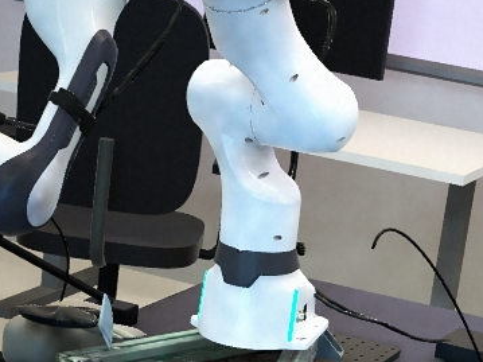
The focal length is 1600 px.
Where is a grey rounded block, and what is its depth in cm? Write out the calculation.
Position in the image: (38, 345)
Edges: (1, 345), (129, 327)
Size in the image = sqrt((129 - 1)^2 + (345 - 327)^2) = 129 px
Actual size ≈ 18.1 cm
Depth = focal length * actual size / size in the image = 1600 * 18.1 / 129 = 224.5 cm
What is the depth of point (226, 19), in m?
2.062
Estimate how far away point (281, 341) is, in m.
2.279
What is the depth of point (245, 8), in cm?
204.6
